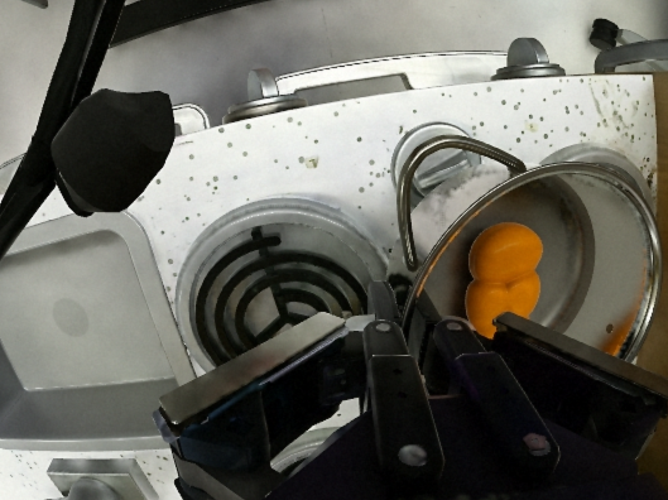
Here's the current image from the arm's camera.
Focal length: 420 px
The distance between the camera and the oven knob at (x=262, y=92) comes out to 9 inches.
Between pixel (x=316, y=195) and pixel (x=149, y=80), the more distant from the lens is pixel (x=149, y=80).
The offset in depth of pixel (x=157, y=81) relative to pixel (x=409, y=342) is 22 inches.
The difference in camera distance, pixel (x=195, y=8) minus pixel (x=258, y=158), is 16 inches.
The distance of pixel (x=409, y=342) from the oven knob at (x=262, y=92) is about 7 inches.
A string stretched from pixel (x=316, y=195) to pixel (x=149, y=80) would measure 26 inches.
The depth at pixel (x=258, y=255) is 9 inches.
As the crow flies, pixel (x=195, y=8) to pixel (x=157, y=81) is 6 inches.
